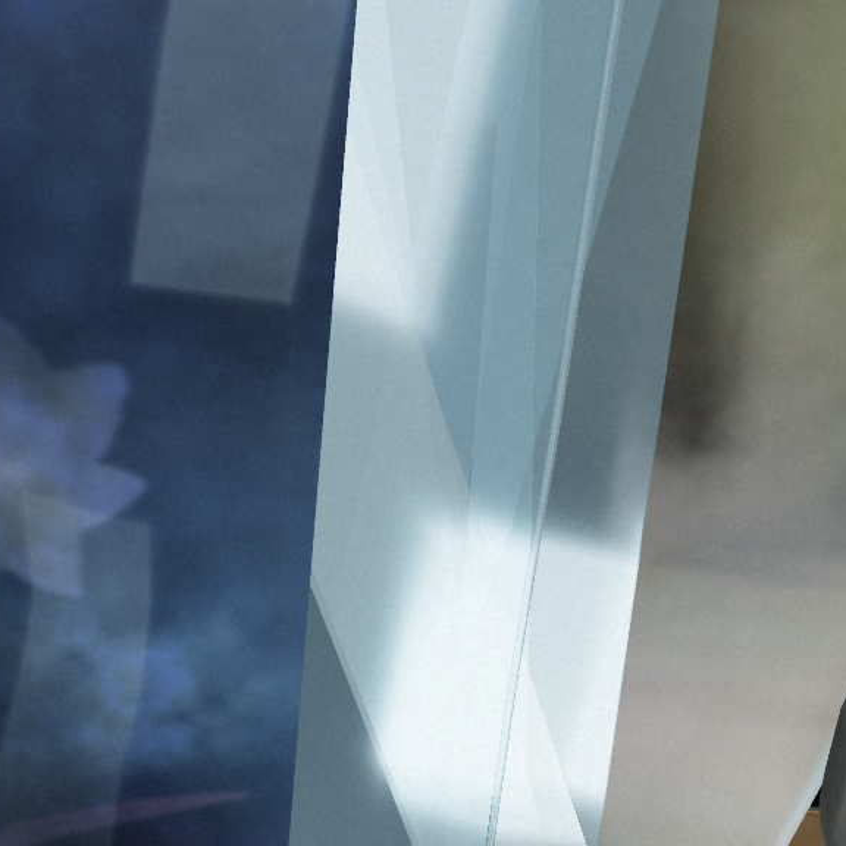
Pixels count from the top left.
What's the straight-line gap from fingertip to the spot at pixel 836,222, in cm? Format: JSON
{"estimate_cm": 6.6}

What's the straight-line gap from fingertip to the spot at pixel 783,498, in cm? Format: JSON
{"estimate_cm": 5.6}

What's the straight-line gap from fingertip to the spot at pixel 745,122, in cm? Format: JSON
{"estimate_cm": 6.5}

